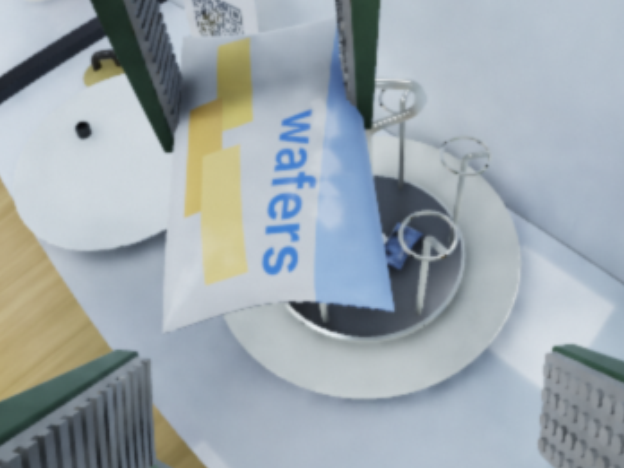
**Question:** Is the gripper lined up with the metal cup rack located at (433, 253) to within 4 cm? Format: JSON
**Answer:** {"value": false}

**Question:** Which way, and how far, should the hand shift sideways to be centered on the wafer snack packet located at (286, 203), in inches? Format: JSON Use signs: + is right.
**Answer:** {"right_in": -0.6}

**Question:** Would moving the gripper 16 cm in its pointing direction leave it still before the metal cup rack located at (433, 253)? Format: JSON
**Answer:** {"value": true}

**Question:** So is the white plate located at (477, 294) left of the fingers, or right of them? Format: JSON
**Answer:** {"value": "right"}

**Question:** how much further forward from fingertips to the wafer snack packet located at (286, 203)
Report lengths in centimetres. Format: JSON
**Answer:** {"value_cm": 4.2}

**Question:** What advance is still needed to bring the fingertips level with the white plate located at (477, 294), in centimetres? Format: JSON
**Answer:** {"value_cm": 35.8}

